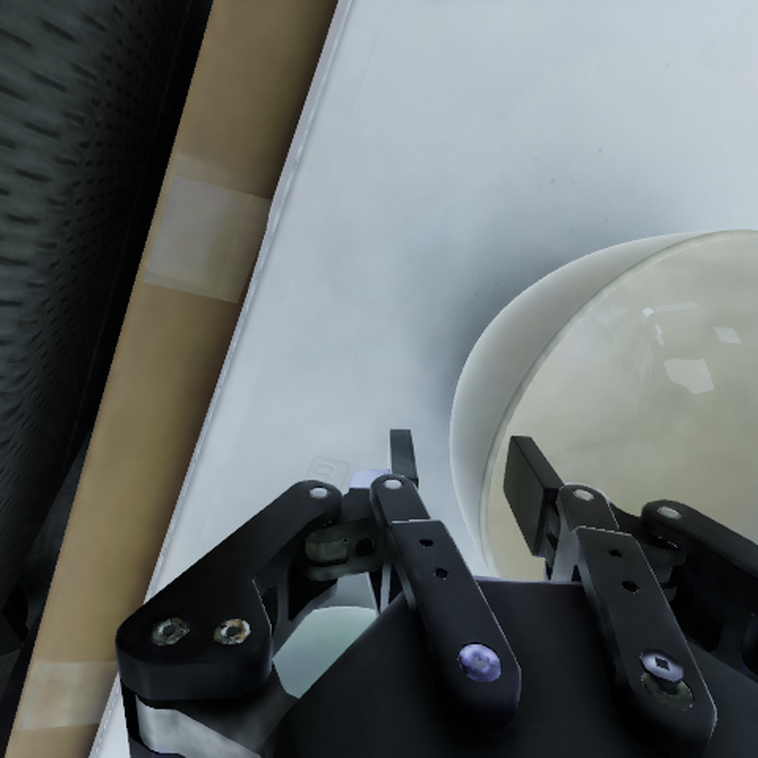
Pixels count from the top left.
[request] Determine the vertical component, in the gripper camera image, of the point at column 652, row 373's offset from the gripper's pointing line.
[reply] Up: 1.0 cm
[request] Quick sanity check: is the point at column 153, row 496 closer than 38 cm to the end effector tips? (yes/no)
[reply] Yes
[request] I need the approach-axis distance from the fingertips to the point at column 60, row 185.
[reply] 6.1 cm
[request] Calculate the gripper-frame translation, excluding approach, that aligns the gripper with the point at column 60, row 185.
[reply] Left: 16.0 cm / up: 9.2 cm
